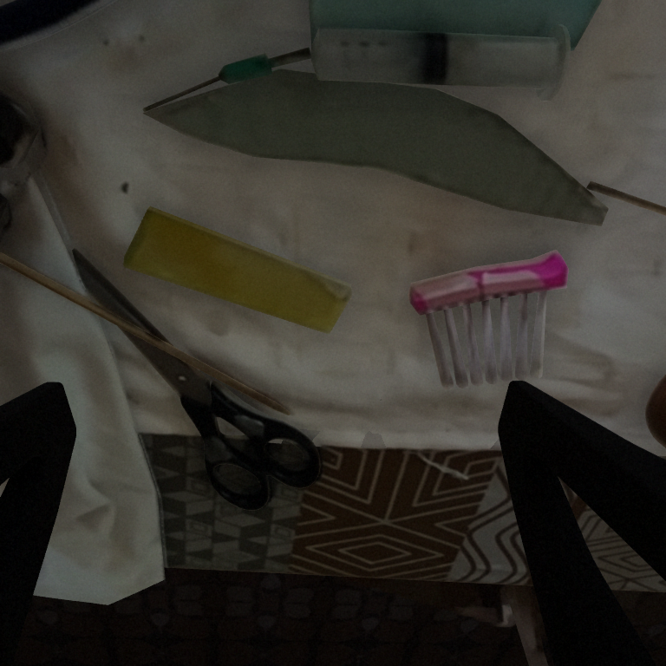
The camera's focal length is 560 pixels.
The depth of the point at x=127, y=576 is 14.0 inches.
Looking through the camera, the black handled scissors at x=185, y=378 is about 10.8 inches away.
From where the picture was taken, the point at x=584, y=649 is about 3.6 inches away.
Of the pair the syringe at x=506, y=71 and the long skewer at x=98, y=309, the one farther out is the long skewer.
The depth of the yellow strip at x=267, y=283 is 9.7 inches.
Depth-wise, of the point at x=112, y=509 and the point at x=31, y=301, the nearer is the point at x=31, y=301.
